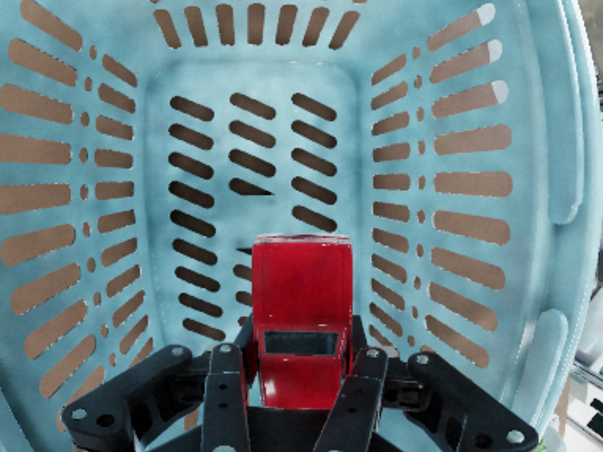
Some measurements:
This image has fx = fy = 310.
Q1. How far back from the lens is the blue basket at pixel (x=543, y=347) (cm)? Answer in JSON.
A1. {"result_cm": 8.6}

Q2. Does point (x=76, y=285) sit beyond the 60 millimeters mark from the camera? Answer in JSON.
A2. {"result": true}

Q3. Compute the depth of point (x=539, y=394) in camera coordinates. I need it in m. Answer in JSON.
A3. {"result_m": 0.083}

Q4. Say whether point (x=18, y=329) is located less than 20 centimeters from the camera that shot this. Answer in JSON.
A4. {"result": true}

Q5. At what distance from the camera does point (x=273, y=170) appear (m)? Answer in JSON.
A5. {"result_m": 0.237}

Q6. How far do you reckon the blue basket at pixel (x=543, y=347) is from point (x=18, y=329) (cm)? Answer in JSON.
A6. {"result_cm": 19.9}

